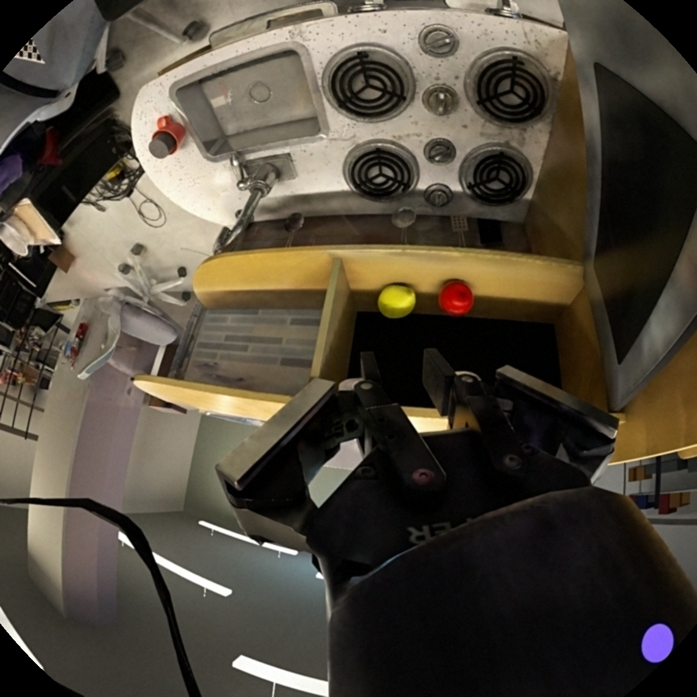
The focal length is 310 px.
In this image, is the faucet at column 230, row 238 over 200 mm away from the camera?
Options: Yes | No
Yes
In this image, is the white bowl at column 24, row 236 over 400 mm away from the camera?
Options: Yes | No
Yes
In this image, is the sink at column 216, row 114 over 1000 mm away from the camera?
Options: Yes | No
No
